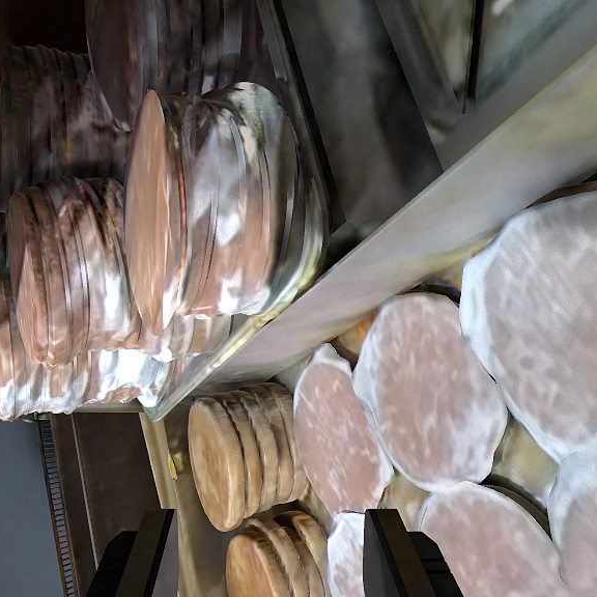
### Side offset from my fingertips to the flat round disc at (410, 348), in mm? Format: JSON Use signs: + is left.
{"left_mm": -83}

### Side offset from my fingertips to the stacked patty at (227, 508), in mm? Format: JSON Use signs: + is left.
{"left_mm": 24}

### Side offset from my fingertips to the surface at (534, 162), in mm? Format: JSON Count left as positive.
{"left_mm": -101}

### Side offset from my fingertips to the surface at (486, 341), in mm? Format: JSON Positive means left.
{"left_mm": -107}

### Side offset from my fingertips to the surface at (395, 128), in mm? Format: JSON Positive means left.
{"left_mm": -65}

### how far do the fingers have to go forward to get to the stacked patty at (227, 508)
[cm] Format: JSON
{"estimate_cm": 30.9}

